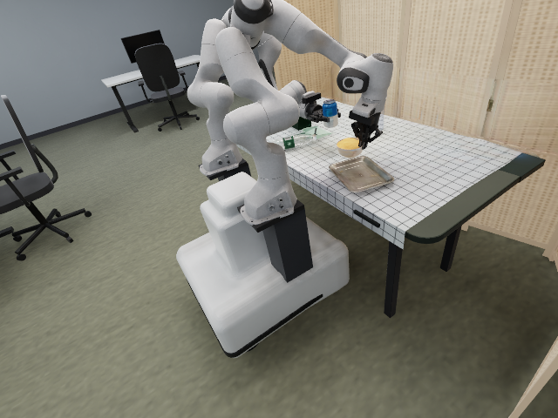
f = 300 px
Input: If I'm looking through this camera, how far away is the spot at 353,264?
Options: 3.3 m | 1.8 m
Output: 1.8 m
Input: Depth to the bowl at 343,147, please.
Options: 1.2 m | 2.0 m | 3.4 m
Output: 1.2 m
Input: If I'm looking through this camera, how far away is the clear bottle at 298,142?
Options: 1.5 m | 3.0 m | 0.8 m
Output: 1.5 m
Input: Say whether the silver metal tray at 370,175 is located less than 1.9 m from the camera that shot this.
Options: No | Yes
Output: Yes
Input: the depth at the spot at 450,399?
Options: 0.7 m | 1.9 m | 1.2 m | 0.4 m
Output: 1.2 m
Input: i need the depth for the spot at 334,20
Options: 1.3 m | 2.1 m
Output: 2.1 m
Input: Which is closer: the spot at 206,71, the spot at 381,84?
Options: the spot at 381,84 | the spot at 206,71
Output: the spot at 381,84
